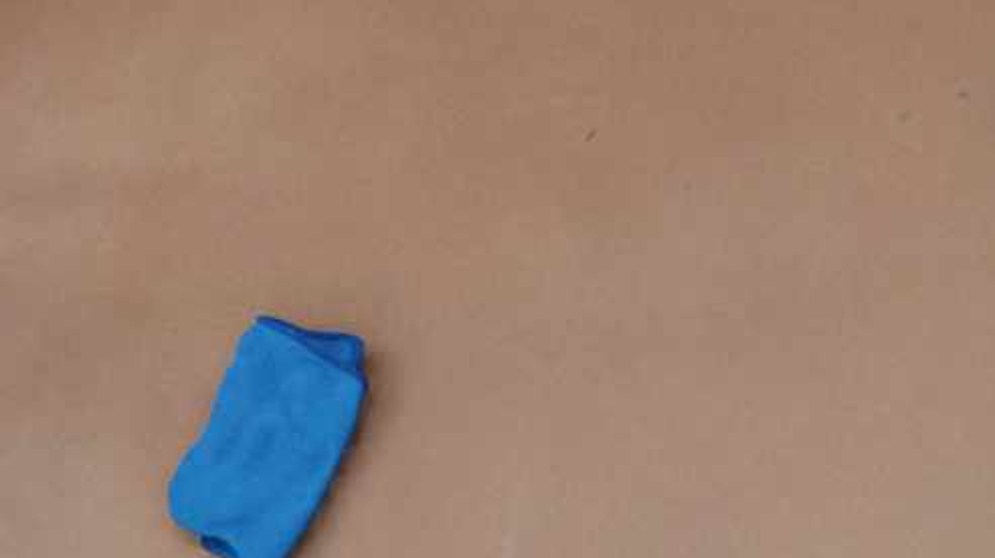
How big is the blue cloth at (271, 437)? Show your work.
Physical size ≈ 16.7 cm
Edges: (215, 555), (323, 331)
Size in the image = √((323 - 215)² + (555 - 331)²) = 249 px
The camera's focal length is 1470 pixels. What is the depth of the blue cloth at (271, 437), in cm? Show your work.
Depth = focal length × physical size / size in the image = 1470 × 16.7 / 249 = 98.6 cm
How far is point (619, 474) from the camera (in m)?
0.843
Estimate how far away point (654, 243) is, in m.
0.895
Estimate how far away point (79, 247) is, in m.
1.182
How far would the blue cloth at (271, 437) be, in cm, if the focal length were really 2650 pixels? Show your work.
Depth = focal length × physical size / size in the image = 2650 × 16.7 / 249 = 177.7 cm
